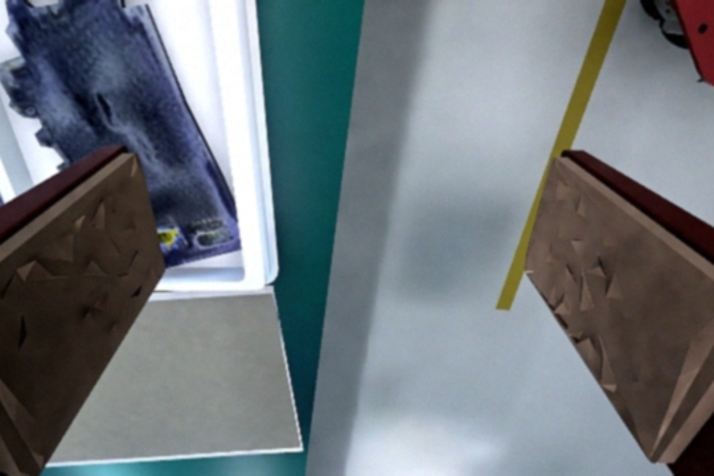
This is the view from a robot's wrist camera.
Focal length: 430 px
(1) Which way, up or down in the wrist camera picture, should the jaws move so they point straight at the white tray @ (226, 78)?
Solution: up
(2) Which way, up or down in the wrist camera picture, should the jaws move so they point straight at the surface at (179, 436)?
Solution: down
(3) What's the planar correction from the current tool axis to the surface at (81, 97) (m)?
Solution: 0.083 left and 0.004 up
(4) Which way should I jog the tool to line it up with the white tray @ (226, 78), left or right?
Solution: left
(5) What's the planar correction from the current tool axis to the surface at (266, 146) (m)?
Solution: 0.027 left and 0.013 down
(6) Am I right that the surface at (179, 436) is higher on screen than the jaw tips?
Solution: no
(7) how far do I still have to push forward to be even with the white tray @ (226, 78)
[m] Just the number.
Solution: 0.071
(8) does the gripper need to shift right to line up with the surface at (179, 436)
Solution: no
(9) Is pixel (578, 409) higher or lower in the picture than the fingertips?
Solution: lower
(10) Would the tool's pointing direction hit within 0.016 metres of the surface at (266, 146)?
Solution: no
